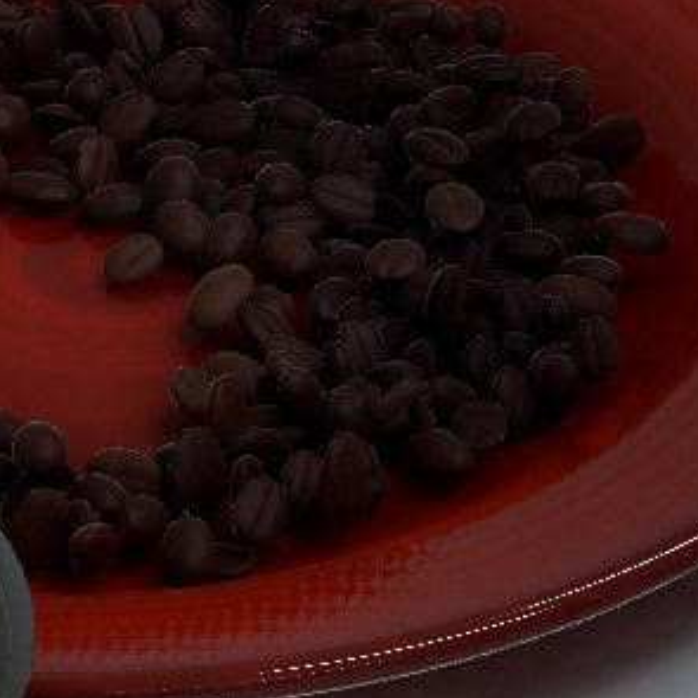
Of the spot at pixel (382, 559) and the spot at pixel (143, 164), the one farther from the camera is the spot at pixel (143, 164).
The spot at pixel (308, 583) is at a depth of 554 millimeters.
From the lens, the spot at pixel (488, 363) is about 607 millimeters away.
